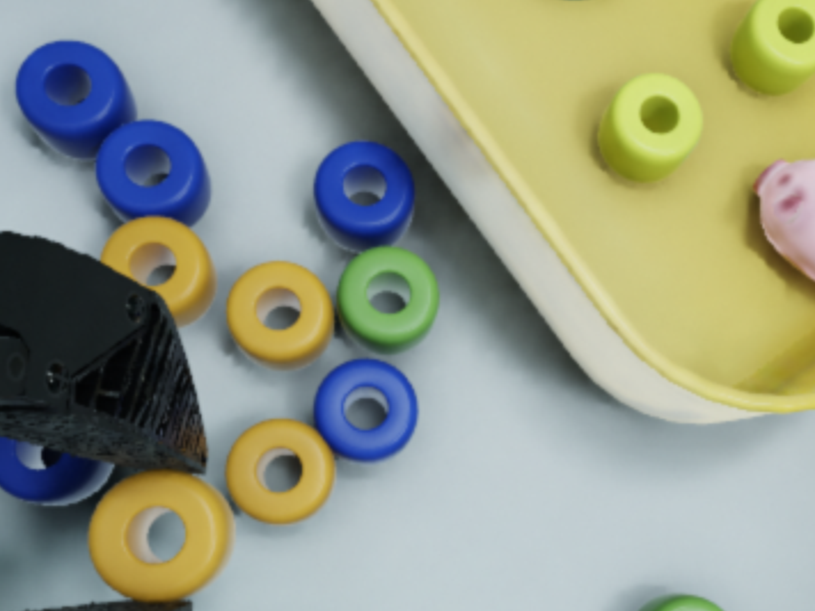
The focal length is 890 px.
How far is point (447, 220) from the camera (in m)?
0.264
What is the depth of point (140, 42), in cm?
25.8
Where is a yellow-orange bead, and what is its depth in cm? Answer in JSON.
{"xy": [122, 525], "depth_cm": 18.1}
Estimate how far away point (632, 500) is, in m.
0.259
